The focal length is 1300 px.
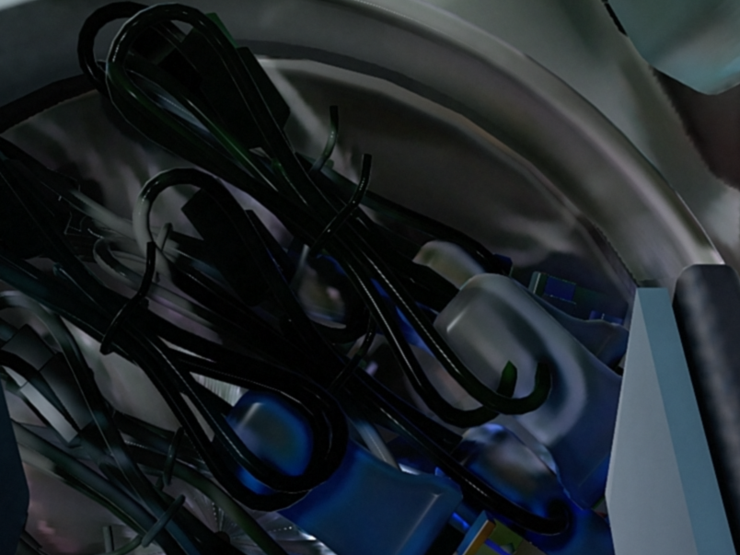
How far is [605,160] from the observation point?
312 mm

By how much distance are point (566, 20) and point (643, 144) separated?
7.2 centimetres

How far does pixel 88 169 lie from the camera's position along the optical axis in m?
0.35

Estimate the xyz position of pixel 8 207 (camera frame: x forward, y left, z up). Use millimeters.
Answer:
(307, 84, 16)

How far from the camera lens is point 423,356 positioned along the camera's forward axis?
351 mm

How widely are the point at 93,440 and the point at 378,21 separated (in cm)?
12.4

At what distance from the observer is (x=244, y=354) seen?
30.1 centimetres

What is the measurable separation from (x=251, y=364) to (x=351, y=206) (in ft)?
0.14

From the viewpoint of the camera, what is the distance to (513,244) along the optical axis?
13.81 inches

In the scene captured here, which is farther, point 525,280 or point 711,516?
point 525,280

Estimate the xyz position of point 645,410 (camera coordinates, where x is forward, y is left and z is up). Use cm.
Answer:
(8.2, -1.7, -0.8)

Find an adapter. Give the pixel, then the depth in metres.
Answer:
(572, 385), 0.296 metres

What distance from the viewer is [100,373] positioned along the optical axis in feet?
1.16

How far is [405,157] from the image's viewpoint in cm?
35.1

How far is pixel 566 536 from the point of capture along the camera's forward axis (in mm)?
311

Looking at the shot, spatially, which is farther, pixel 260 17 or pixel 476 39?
pixel 260 17

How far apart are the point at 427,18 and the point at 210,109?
5.8 cm

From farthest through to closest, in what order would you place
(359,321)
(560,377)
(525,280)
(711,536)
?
(525,280)
(359,321)
(560,377)
(711,536)
